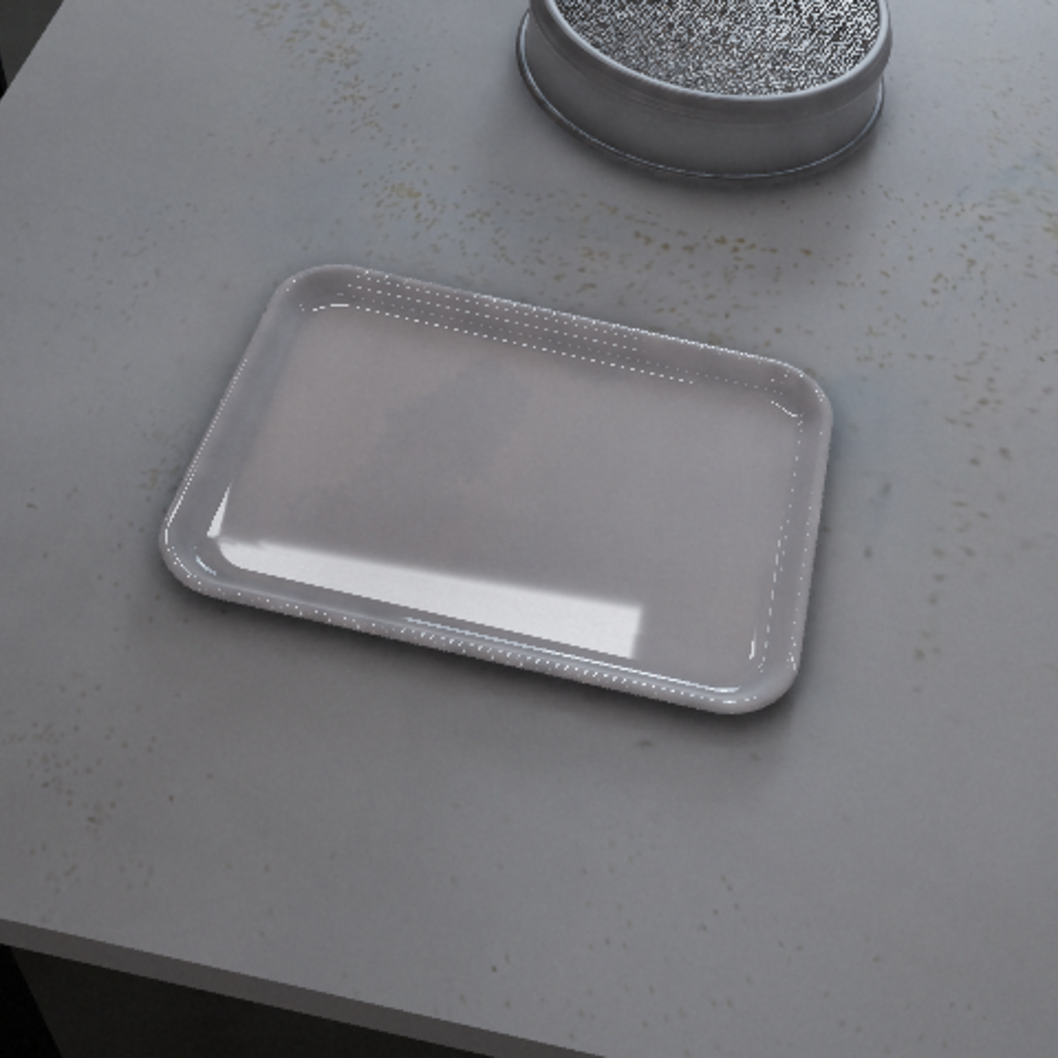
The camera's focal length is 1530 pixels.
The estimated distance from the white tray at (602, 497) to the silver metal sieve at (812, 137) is twenty-six centimetres.
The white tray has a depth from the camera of sixty-six centimetres.
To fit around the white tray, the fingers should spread twenty-six centimetres.
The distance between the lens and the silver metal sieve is eighty centimetres.
